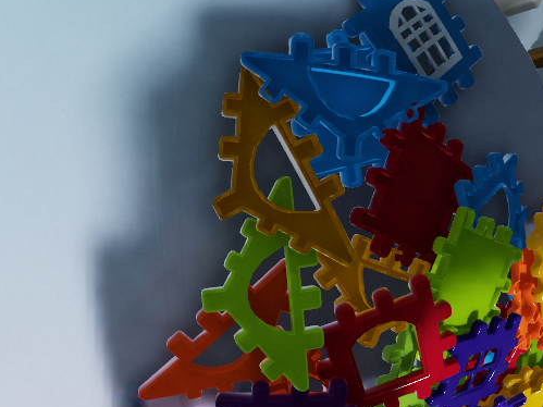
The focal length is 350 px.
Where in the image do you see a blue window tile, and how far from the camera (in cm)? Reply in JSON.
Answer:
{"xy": [374, 27], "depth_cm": 10.8}

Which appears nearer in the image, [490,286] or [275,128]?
[275,128]

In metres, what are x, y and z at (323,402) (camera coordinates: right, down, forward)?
(0.019, 0.071, 0.113)

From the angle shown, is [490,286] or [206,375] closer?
[206,375]

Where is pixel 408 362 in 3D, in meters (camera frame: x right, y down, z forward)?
(0.058, 0.066, 0.130)

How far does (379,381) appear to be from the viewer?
126mm

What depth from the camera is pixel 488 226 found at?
0.125 metres

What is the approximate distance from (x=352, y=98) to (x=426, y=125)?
3.3 cm

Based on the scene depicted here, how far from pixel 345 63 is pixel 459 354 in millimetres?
120

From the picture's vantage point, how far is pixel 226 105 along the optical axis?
105 mm

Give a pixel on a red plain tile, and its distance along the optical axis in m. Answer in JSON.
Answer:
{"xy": [395, 205], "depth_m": 0.119}

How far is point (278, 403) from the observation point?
11.2cm

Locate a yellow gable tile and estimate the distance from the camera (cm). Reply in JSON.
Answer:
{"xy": [324, 226], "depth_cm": 10.9}

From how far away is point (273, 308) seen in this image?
114 millimetres

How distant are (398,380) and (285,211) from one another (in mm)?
82

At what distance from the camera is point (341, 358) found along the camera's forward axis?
0.380 ft

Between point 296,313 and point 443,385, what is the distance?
8.2cm

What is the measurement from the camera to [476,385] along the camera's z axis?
0.136 meters

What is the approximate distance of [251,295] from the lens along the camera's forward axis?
0.112m

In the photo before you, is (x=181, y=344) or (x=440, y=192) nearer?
(x=181, y=344)
